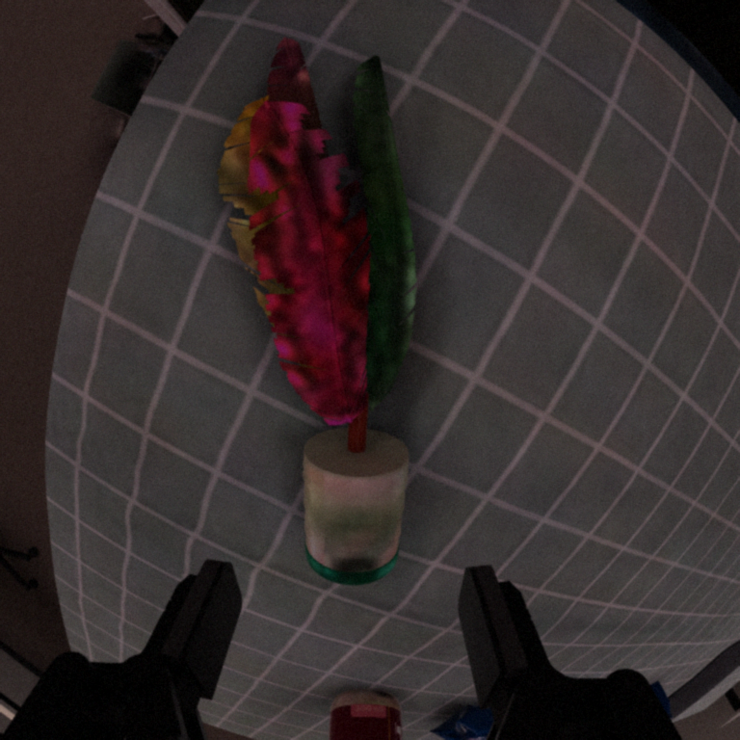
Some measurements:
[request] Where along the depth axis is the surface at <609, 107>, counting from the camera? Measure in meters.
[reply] 0.113 meters
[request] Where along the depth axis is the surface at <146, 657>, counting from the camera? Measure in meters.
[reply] 0.056 meters
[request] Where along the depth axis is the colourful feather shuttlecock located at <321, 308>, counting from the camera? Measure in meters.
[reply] 0.107 meters
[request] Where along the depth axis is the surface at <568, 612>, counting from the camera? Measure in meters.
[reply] 0.193 meters
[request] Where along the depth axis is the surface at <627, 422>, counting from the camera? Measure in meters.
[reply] 0.155 meters
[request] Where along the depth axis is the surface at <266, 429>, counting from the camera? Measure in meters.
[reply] 0.154 meters
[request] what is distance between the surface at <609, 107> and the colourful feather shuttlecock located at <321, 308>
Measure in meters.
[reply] 0.152 meters
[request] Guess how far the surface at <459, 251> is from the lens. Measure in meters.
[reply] 0.134 meters
